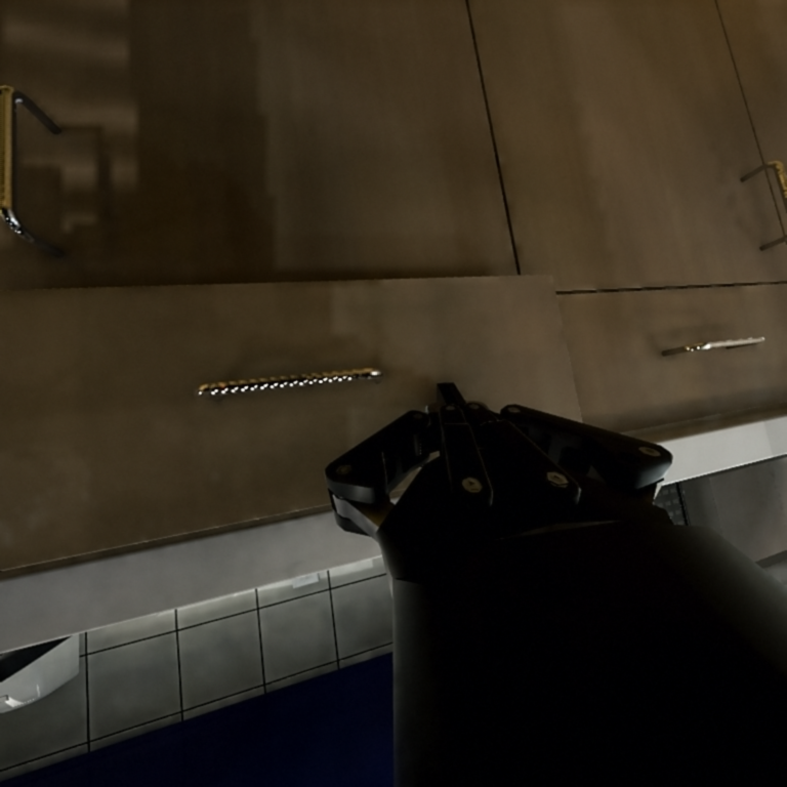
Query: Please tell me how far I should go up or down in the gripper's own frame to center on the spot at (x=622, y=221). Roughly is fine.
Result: Up 6 in.
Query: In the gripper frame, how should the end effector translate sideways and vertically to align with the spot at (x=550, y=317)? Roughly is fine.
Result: Right 4 in and up 2 in.
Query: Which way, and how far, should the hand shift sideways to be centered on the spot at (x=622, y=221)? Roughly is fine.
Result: Right 9 in.
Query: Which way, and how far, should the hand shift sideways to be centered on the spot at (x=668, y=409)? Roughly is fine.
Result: Right 11 in.
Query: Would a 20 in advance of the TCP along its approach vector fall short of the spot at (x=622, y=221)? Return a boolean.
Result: False
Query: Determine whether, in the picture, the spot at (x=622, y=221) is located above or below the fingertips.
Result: Above.
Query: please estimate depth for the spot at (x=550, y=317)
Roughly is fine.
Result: 8 in.
